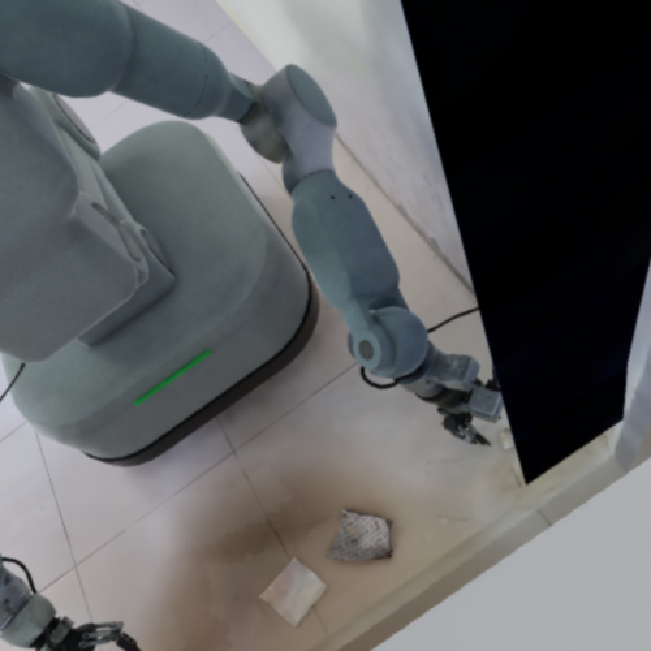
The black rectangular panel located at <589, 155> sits 285 mm from the camera.
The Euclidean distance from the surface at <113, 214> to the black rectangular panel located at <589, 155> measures 906 mm.
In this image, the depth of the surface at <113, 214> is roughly 1041 mm.
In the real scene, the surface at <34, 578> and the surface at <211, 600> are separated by 425 mm, point to point.
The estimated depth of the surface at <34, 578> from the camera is 1175 mm.
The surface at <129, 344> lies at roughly 1000 mm from the camera.
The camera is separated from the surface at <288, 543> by 1010 mm.
